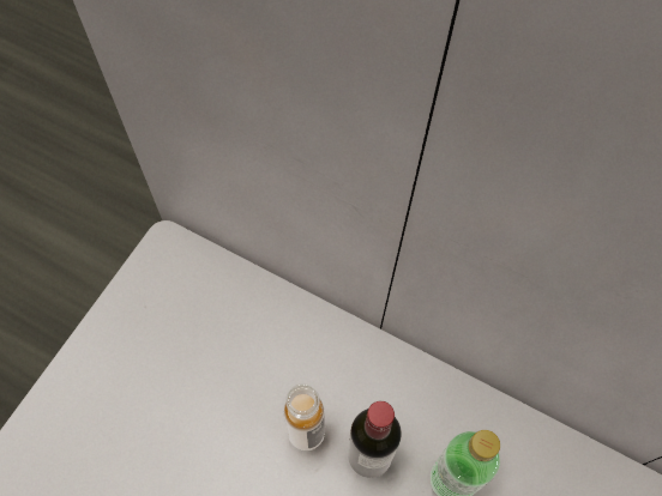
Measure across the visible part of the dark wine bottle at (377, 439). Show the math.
True size ≈ 5.8 cm
Opposite edges: (350, 436), (399, 442)
Size in pixels = √((399 - 350)² + (442 - 436)²) = 49 px
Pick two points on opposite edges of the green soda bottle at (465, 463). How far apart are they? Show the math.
True size ≈ 5.8 cm
Opposite edges: (447, 445), (485, 483)
Size in pixels = √((485 - 447)² + (483 - 445)²) = 54 px
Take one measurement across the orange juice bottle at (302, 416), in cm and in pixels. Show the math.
True size ≈ 5.0 cm
Opposite edges: (284, 416), (325, 416)
Size in pixels = 325 - 284 = 41 px
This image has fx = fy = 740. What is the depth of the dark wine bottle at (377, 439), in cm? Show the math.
Distance from the camera = focal length × true size / size in pixels = 740 × 5.8 / 49 = 87.6 cm
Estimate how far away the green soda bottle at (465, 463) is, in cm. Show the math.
Distance from the camera = focal length × true size / size in pixels = 740 × 5.8 / 54 = 79.5 cm
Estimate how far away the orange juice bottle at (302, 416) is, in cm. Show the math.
Distance from the camera = focal length × true size / size in pixels = 740 × 5.0 / 41 = 90.2 cm
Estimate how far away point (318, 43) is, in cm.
61.3
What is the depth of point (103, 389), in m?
1.067
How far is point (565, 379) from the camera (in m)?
0.903
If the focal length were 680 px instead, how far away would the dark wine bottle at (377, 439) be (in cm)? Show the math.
Distance from the camera = focal length × true size / size in pixels = 680 × 5.8 / 49 = 80.5 cm
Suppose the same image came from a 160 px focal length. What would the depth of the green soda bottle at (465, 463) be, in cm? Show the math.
Distance from the camera = focal length × true size / size in pixels = 160 × 5.8 / 54 = 17.2 cm
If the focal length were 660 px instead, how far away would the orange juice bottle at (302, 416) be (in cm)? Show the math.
Distance from the camera = focal length × true size / size in pixels = 660 × 5.0 / 41 = 80.5 cm
